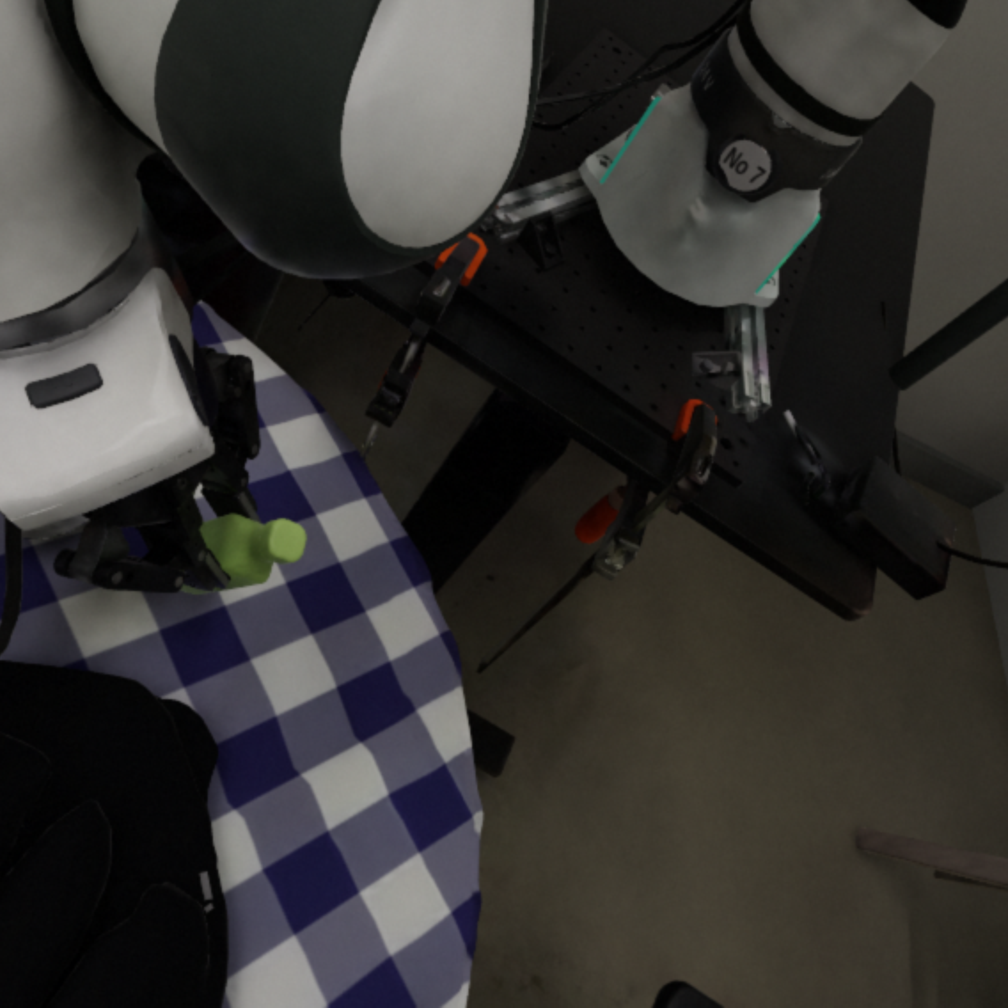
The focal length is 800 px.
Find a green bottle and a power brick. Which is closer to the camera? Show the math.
Green bottle: pixel (245, 549), depth ≈ 42.7 cm
Power brick: pixel (872, 503), depth ≈ 62.1 cm
Comparison: 42.7 < 62.1
Answer: green bottle
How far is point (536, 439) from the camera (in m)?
0.693
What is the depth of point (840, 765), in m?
1.700
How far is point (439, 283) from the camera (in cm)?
51.1
